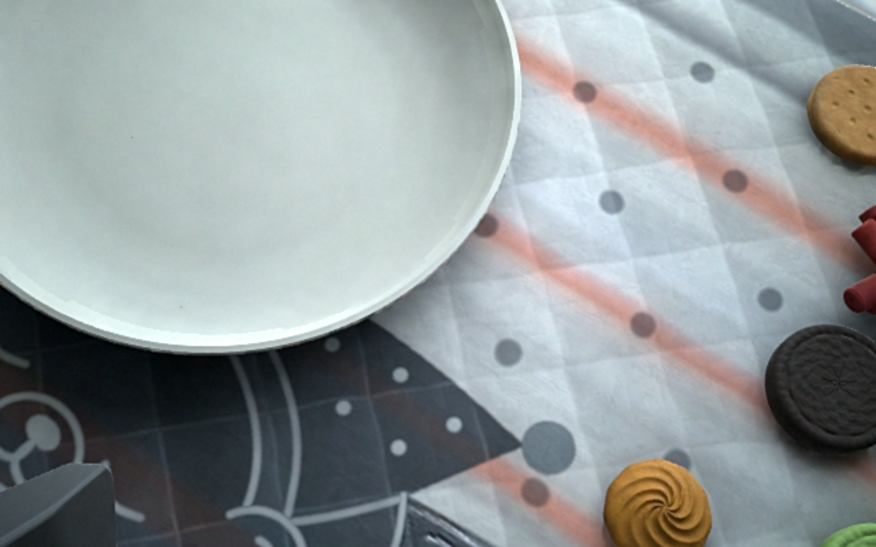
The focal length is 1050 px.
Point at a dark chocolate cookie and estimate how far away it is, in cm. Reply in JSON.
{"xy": [815, 389], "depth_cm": 33.7}
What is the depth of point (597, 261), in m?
0.360
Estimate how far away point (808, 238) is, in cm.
37.0
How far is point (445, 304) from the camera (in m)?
0.350
